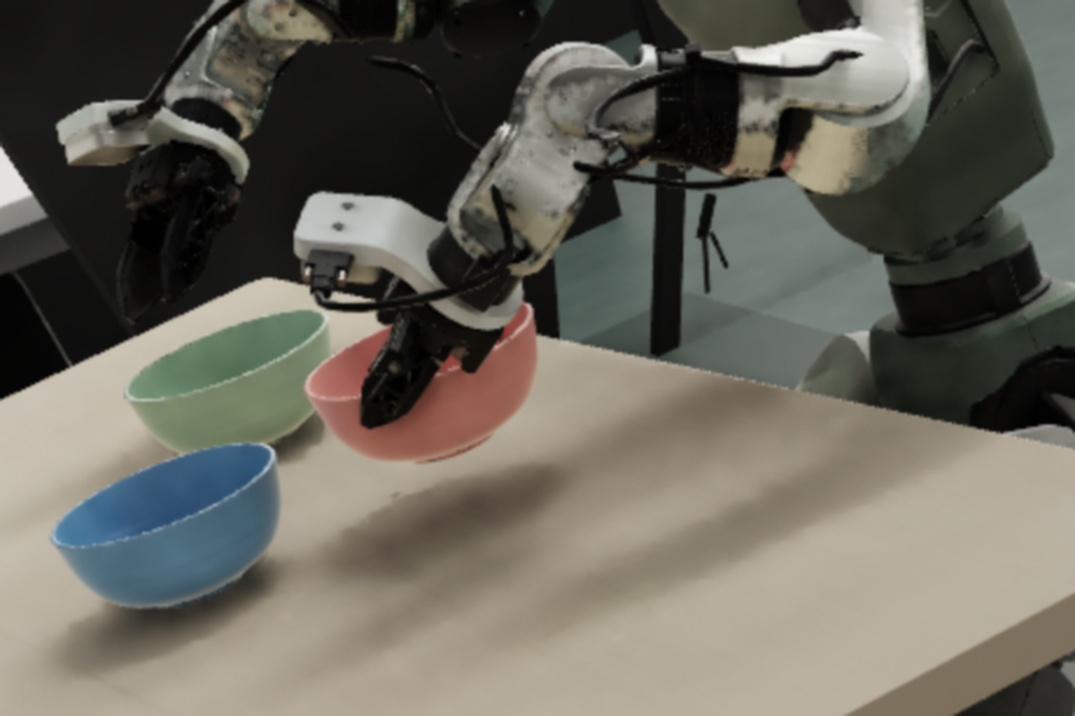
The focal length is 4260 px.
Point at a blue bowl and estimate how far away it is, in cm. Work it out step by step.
Location: (162, 514)
Edges: (74, 573), (282, 490)
Apparent span = √((282 − 74)² + (573 − 490)²) = 224 px
Actual span ≈ 12.2 cm
Depth = focal length × actual span ÷ apparent span = 4260 × 12.2 ÷ 224 = 232.0 cm
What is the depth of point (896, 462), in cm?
214.2
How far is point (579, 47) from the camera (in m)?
2.143
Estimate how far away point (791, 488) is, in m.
2.163
